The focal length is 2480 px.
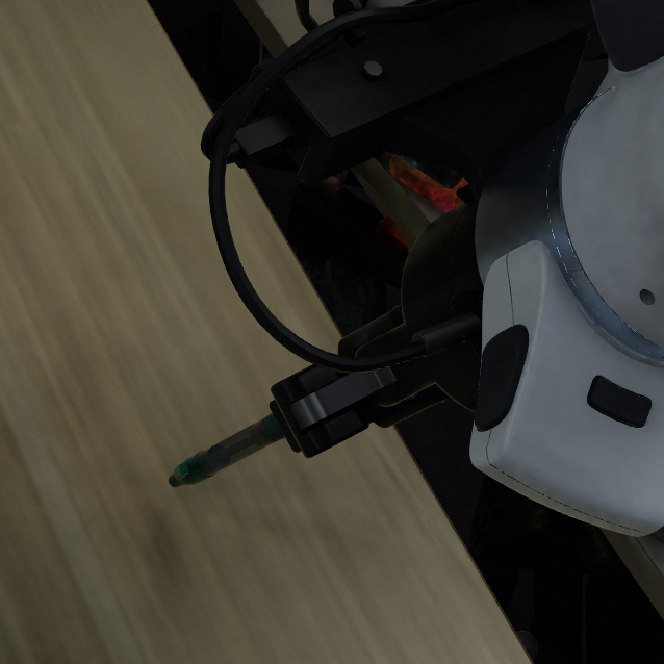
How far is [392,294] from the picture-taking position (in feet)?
7.937

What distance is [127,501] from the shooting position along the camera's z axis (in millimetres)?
1030

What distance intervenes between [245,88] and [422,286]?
101 mm

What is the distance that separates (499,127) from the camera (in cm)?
77.7

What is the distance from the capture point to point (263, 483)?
1051 millimetres

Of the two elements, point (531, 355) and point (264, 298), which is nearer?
point (531, 355)

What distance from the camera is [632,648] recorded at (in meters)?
1.530

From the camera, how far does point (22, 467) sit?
1034 millimetres

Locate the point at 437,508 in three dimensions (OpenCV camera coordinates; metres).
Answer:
(0.045, 0.075, 1.057)

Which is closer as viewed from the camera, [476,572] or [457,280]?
[457,280]

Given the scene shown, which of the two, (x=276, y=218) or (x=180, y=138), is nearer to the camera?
(x=180, y=138)

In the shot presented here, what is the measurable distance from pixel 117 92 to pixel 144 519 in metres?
0.290

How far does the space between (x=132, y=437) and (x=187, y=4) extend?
37.42 inches

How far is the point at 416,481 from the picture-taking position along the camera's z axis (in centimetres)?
106.7

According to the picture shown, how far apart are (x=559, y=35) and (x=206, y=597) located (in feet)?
1.027

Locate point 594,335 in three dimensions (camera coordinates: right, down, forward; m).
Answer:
(0.077, 0.001, 0.728)

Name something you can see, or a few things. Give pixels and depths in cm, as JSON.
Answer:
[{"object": "green pen", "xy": [196, 463], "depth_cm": 99.7}]

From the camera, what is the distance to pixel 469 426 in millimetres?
2299
